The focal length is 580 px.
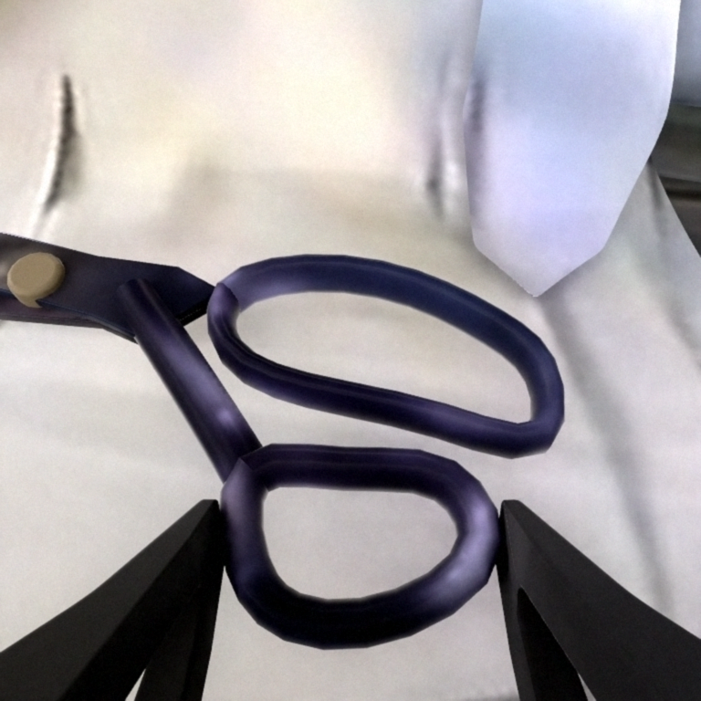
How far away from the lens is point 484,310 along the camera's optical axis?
0.122 metres

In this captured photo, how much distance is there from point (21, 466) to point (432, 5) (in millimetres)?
207

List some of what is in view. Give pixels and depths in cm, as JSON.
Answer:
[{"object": "dark scissors", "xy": [170, 301], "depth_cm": 12.9}]

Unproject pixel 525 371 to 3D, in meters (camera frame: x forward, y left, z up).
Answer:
(0.120, -0.037, -0.004)

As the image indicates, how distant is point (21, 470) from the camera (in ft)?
0.547

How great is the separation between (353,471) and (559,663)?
0.044 meters

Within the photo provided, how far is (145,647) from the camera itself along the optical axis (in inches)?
2.81

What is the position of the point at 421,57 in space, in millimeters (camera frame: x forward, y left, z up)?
(212, -26, 108)

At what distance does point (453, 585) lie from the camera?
0.312 feet

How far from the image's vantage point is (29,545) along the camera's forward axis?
0.157m

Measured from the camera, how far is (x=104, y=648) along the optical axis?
6.1cm

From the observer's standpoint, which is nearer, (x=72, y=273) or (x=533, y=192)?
(x=72, y=273)

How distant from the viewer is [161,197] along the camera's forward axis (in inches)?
8.86

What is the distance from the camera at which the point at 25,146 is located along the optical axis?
0.239 metres

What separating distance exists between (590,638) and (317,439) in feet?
0.372

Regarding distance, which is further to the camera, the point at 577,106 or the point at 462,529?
the point at 577,106

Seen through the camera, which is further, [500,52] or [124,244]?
[124,244]

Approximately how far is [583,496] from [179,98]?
0.701ft
